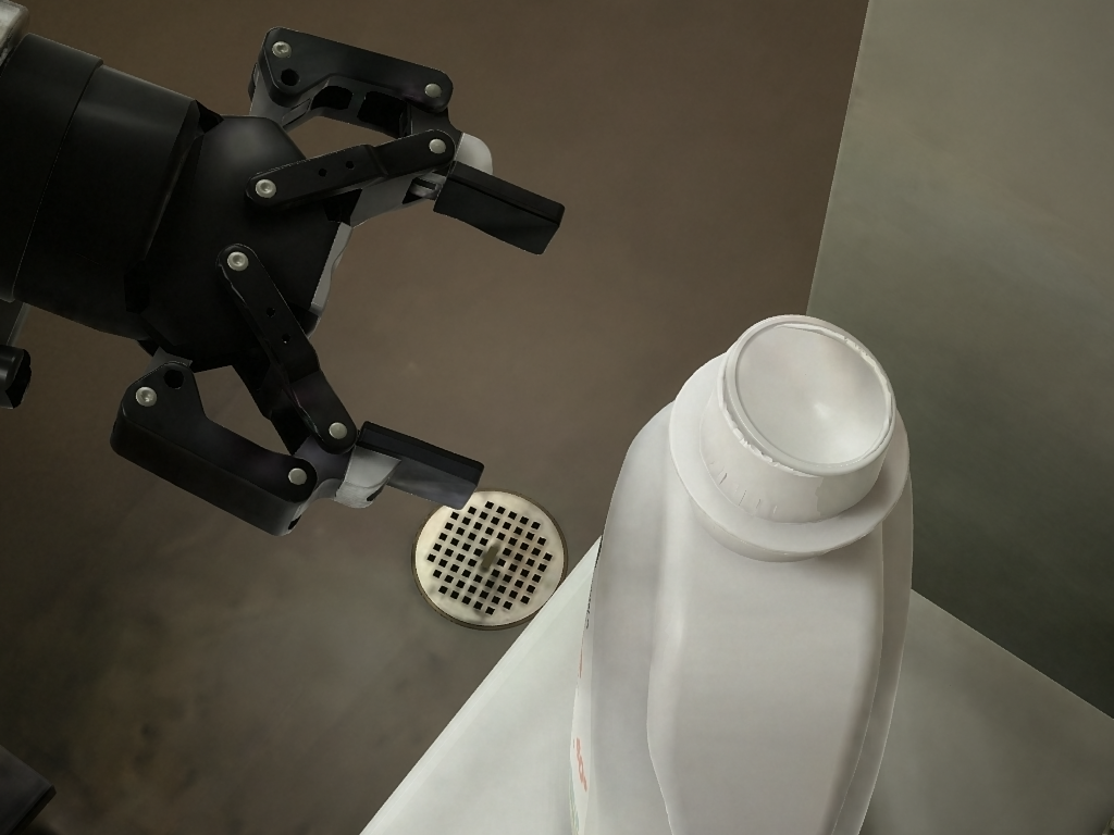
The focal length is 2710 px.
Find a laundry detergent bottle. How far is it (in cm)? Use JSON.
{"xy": [732, 588], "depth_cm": 81.7}
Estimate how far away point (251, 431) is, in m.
2.378
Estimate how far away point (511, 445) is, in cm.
237.6
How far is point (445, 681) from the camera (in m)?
2.272
